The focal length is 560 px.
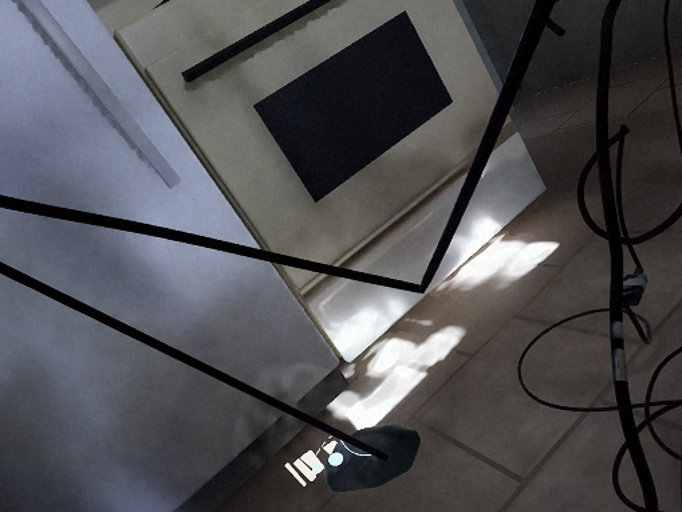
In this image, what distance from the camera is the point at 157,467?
1.103 m

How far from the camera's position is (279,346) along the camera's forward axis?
1199 millimetres

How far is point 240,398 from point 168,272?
301 millimetres

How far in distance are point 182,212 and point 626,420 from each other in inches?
35.84

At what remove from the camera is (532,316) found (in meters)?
1.142

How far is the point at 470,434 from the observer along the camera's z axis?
0.950 meters

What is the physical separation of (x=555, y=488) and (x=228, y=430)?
66.2 centimetres

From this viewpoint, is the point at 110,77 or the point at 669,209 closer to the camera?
the point at 110,77

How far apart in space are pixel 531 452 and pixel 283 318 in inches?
22.53

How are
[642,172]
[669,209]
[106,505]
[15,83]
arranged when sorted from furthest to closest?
[642,172], [669,209], [106,505], [15,83]

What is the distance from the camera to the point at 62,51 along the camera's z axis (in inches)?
37.82

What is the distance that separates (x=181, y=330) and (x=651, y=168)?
120.9 centimetres

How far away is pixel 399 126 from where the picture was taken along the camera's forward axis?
1347mm

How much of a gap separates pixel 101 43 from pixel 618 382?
1.020 m

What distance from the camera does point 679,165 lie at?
133.2 cm

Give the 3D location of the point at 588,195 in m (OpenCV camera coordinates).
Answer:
(0.667, -0.164, 1.471)

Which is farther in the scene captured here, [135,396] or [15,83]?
[135,396]

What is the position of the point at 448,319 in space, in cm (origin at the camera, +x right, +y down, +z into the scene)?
(25.7, 15.3, 132.7)

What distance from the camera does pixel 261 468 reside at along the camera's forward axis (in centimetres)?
123.1

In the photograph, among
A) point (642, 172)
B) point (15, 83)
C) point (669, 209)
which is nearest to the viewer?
point (15, 83)

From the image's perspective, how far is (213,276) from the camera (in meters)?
1.134

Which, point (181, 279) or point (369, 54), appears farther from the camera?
point (369, 54)

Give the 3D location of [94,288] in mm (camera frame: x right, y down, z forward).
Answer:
(-451, 60, 1042)
